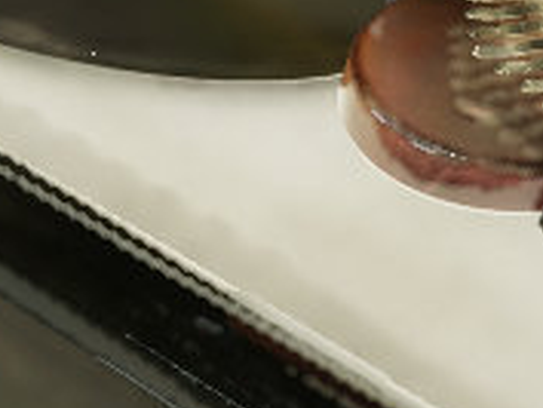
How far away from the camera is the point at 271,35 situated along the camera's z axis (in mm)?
320

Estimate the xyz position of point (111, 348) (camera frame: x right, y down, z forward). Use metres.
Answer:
(-0.024, 0.022, 0.163)

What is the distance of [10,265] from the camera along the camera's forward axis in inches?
6.63

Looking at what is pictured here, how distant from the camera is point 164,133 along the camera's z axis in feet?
0.987

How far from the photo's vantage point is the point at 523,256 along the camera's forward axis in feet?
0.967

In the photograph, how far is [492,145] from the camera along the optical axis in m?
0.203

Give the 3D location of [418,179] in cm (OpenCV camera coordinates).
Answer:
(2.8, -0.5, 20.8)

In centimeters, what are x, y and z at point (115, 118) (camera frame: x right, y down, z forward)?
(-4.4, -2.4, 30.1)

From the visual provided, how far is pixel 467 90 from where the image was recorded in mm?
211

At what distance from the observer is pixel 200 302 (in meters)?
0.176

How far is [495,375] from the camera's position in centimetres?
27.0

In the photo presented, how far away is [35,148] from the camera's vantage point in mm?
290
